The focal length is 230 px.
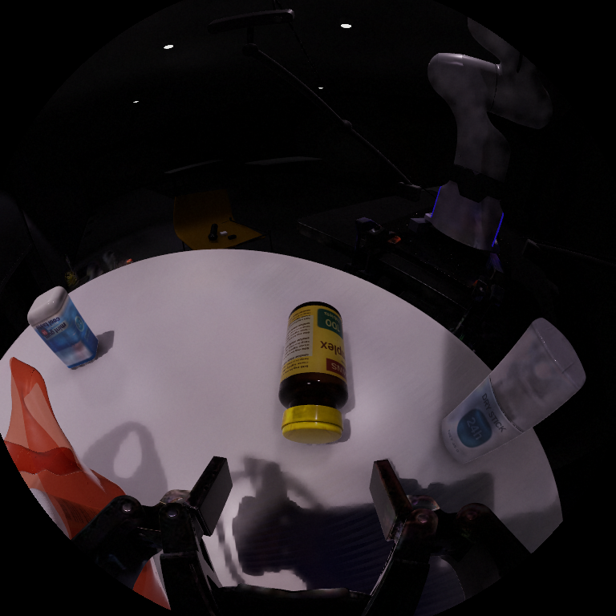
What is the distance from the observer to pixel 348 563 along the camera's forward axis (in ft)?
0.26

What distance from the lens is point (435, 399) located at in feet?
0.56

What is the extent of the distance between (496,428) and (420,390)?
0.09 meters

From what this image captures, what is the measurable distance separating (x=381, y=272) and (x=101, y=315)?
0.47m

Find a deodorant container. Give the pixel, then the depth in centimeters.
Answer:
(469, 434), 11.2 centimeters

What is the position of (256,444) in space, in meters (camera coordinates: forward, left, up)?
(0.147, 0.039, -0.102)

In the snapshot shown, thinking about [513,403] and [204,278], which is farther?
[204,278]

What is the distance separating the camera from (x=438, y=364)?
19.9cm

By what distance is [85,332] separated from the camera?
0.18 m

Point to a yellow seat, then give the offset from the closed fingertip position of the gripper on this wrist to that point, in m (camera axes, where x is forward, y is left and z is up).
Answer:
(196,221), offset (1.148, 0.697, 0.624)

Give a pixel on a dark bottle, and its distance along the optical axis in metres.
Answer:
[320, 354], 0.153 metres

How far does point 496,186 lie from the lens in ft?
0.88

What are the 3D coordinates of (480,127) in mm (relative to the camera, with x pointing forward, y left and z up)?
(221, -293, 305)

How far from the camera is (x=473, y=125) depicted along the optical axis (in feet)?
0.75

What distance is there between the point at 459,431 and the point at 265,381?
0.16 metres

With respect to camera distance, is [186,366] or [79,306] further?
[79,306]

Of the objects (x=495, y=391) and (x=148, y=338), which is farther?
(x=148, y=338)

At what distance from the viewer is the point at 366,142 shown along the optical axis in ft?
1.89

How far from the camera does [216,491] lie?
0.234 feet

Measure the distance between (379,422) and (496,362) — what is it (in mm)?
849
